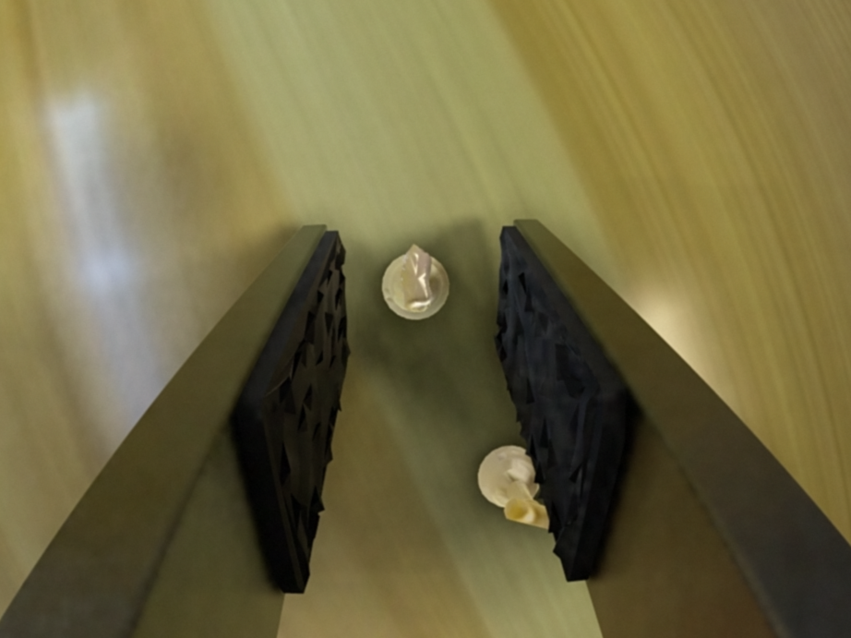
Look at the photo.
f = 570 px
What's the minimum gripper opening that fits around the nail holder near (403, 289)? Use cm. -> Somewhere near 1.2 cm.
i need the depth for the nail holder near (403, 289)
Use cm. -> Close to 8.1 cm.
